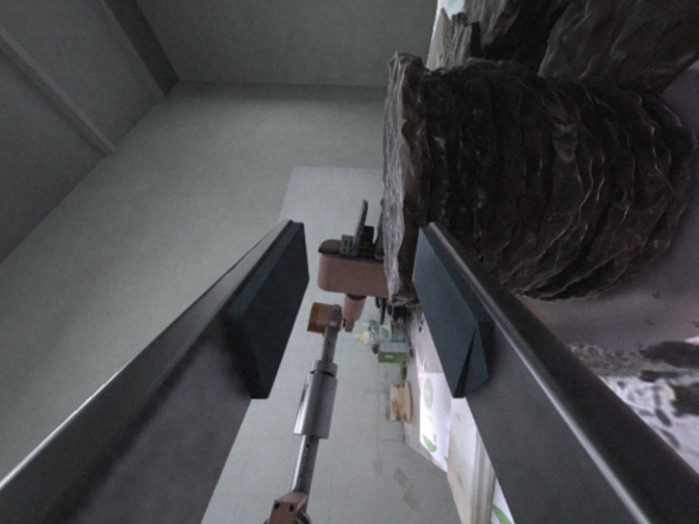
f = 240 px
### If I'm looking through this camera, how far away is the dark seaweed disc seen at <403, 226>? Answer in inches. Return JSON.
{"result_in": 5.0}

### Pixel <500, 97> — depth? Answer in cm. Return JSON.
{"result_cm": 13.3}

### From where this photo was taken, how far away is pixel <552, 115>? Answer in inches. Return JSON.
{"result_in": 5.0}

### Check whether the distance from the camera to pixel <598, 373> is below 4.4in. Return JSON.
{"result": false}

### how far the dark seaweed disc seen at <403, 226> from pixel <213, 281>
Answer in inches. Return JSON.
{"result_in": 70.5}

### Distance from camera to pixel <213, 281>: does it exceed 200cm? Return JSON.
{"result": false}

